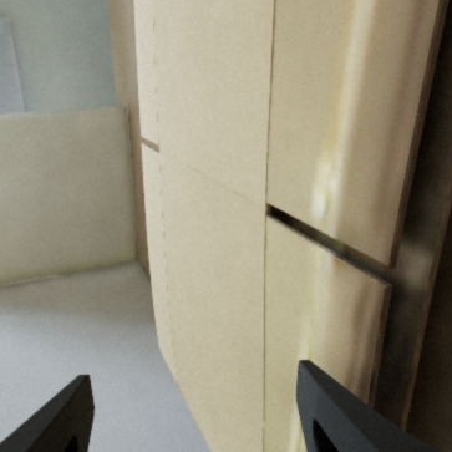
Could you estimate how far the spot at (x=211, y=366) is from the fingertips of the gripper? Tell me briefly.
=> Distance is 133 mm.
Gripper needs to face the spot at (x=284, y=440). What's the shift across and up/down? Tell me briefly.
=> Slide 39 mm right and 65 mm down.
